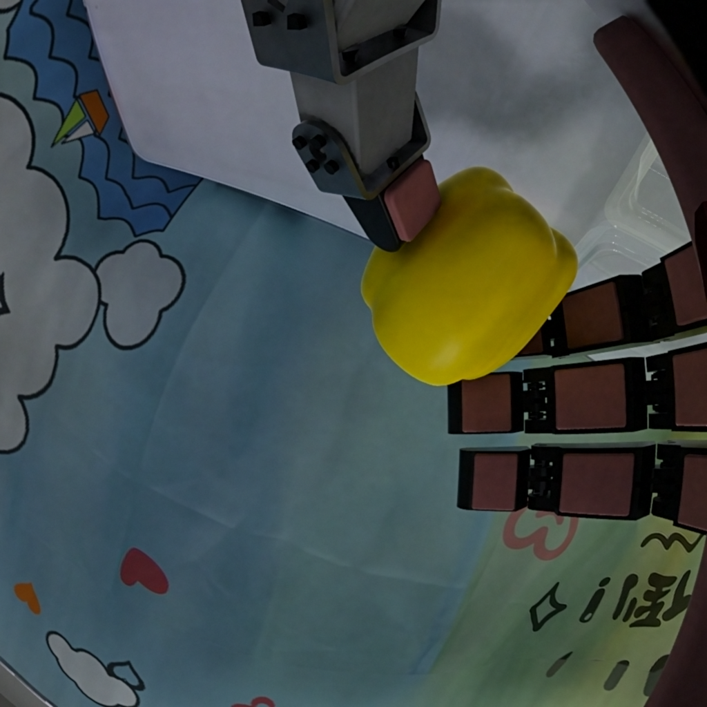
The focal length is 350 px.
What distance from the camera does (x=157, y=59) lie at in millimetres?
204

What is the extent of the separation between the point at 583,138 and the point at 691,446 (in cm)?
21.0

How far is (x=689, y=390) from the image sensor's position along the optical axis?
7.3 centimetres

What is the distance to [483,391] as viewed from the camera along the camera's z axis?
0.444ft

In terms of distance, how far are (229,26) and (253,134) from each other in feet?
0.395

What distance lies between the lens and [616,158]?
0.552 ft

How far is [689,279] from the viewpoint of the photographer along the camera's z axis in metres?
0.072

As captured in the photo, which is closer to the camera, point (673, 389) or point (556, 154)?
point (673, 389)

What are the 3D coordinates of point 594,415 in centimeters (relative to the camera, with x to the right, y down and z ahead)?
(9.1, 2.3, 10.7)

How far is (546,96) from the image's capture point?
0.514 feet

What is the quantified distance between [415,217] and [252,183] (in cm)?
32.9

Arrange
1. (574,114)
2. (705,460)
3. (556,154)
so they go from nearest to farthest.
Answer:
(705,460), (574,114), (556,154)

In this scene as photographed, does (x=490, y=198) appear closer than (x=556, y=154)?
Yes

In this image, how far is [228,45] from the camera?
18.9 centimetres

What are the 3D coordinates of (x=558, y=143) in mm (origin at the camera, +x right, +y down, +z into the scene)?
(146, -150, 185)

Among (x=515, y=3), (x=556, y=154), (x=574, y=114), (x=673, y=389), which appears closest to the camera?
(x=673, y=389)

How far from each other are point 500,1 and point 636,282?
17.5cm

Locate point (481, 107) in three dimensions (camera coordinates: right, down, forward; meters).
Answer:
(0.089, -0.172, 0.188)

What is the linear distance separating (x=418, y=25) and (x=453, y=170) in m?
0.214

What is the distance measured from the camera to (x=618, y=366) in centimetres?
10.2

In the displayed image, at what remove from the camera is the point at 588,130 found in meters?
0.163

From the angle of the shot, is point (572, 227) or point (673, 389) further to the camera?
point (572, 227)

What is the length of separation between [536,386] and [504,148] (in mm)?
188
